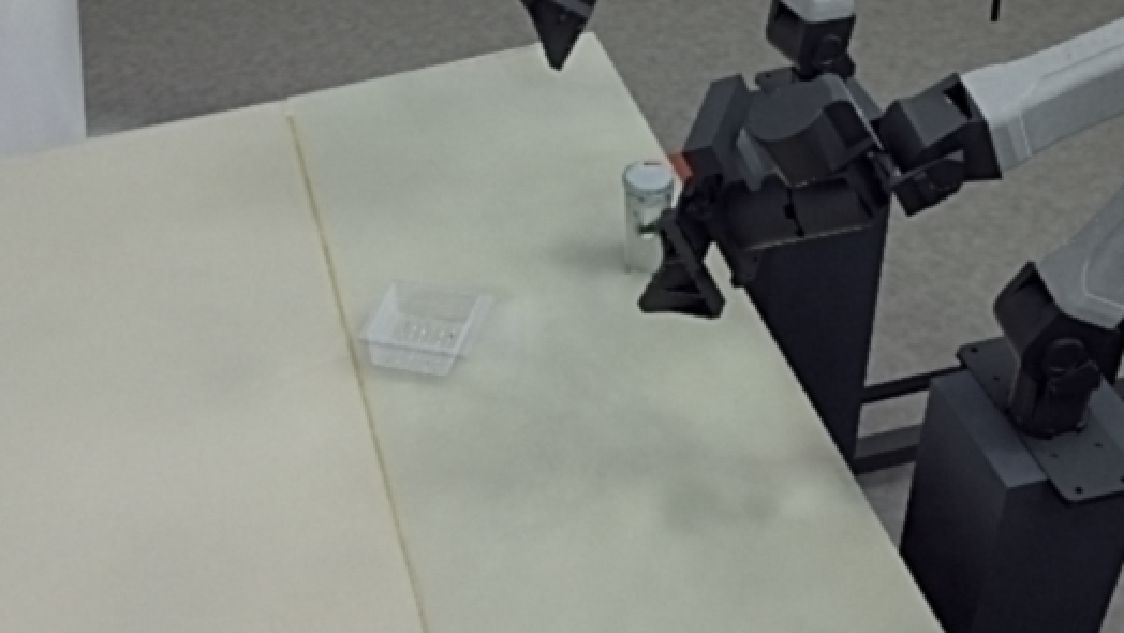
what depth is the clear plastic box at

Looks like 5.0 feet.

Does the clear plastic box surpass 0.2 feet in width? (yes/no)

Yes.

